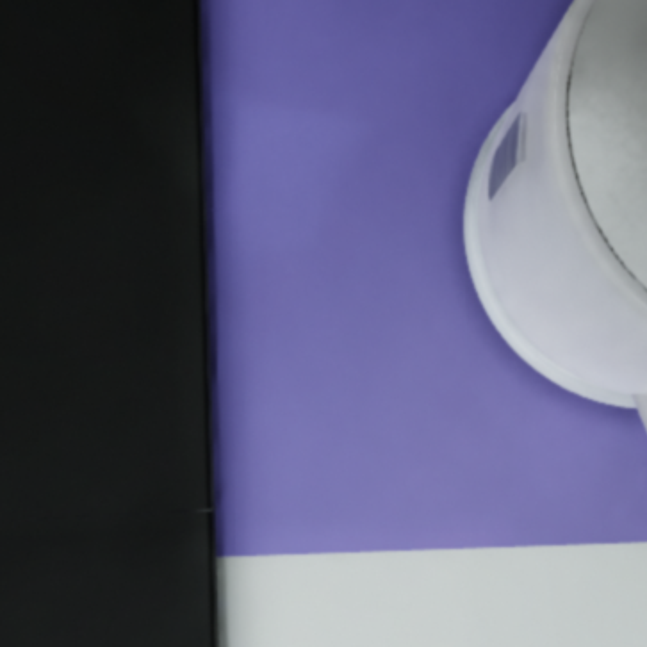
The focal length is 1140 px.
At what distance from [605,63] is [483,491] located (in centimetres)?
21.4

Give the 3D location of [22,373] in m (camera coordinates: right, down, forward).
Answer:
(-0.112, 0.018, 0.438)

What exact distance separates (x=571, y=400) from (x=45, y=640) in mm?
212

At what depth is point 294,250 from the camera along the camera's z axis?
445 millimetres

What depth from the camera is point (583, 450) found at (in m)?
0.432

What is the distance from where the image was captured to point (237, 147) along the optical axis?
44.9 centimetres

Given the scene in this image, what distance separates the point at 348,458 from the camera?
438 mm

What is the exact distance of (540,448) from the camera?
0.433 meters

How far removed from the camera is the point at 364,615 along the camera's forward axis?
435 mm

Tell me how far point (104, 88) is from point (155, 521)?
0.165 metres

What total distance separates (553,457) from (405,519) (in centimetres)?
6.1

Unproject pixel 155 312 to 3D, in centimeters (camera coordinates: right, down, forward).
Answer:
(-6.3, -0.4, 43.6)

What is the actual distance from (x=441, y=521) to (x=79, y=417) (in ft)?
0.461

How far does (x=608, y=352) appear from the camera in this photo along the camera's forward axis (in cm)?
32.1

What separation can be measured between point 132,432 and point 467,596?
0.139m

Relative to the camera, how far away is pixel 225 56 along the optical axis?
17.78 inches

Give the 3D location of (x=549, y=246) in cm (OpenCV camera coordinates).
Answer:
(5.9, -2.0, 29.4)

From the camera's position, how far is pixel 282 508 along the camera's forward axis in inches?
17.26
